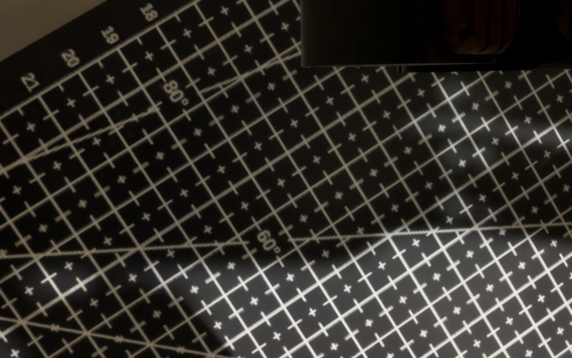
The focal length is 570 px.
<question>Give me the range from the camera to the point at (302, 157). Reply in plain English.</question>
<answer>Estimated at 5.3 in.</answer>
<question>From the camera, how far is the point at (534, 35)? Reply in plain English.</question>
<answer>I'd say 2.5 in.</answer>
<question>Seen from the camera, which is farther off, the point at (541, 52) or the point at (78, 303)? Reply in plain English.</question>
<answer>The point at (78, 303) is more distant.</answer>
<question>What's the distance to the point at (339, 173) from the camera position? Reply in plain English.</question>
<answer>Estimated at 5.3 in.</answer>
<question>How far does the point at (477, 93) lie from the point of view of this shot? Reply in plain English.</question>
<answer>The camera is 5.5 in from the point at (477, 93).</answer>
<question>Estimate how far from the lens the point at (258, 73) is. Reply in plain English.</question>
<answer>I'd estimate 5.2 in.</answer>
